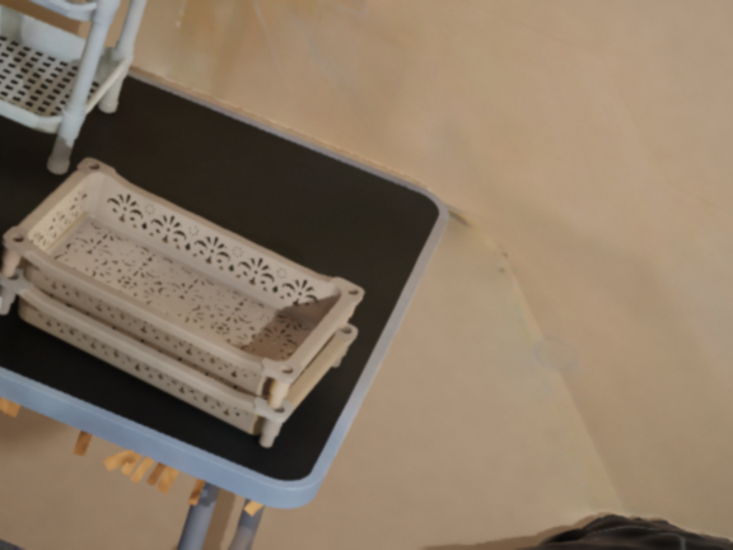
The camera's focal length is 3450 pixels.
distance from camera to the point at [303, 335]	3.4 m
the point at [126, 29] distance from lens	3.7 m
distance camera to the stacked beige baskets @ [339, 310]	3.4 m
